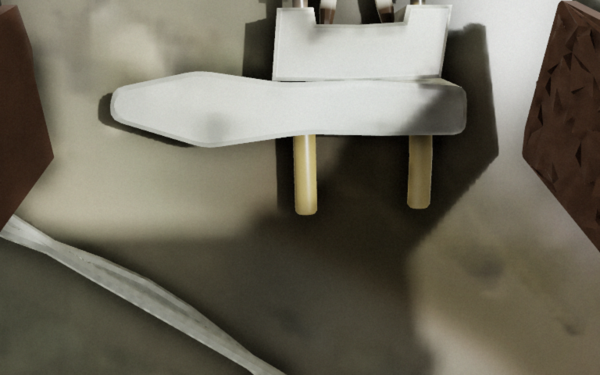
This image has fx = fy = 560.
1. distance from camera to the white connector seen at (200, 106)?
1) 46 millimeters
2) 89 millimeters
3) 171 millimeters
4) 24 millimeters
2
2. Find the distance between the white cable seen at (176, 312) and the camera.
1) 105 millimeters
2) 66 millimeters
1
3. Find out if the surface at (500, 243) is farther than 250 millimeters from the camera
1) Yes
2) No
2
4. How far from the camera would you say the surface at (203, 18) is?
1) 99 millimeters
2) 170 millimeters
1
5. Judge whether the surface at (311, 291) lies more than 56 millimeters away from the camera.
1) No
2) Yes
2
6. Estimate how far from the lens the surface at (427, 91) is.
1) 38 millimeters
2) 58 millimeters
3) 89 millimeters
3
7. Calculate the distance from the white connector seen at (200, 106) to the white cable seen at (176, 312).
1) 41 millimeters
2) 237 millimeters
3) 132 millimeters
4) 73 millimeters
1
